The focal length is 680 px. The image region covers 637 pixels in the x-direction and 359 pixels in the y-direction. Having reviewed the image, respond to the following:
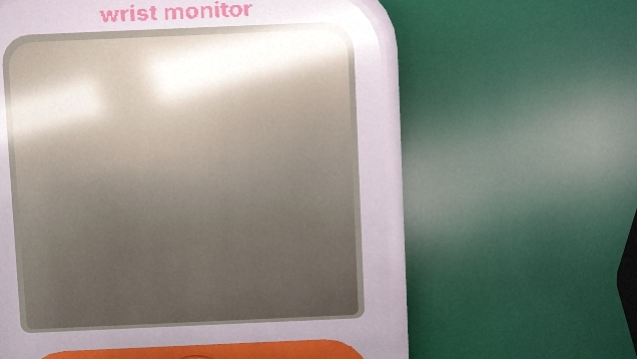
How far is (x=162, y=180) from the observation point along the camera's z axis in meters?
0.109

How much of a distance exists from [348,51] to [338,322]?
4.4cm

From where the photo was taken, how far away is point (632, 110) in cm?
13.8

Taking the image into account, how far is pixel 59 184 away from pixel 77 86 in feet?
0.052

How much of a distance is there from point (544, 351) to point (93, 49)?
10.1 centimetres

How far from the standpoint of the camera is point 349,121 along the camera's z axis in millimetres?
108

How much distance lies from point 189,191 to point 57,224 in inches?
0.86

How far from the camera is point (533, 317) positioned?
13.5cm

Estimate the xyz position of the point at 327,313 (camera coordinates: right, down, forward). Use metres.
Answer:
(0.001, 0.022, 0.110)

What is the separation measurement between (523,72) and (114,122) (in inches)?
3.19

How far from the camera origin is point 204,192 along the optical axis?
0.357 feet

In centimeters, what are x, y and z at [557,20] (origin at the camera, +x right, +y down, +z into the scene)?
(4.9, -3.3, 13.9)

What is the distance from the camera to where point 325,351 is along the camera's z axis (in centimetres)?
11.1

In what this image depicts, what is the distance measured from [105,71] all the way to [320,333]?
0.054 metres

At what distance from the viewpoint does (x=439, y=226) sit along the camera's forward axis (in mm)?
136

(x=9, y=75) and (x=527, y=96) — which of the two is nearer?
(x=9, y=75)

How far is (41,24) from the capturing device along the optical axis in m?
0.107

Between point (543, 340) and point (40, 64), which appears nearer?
point (40, 64)

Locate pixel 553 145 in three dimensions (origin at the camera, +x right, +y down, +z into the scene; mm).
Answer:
(47, -7, 137)

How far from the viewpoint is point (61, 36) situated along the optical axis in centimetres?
10.7
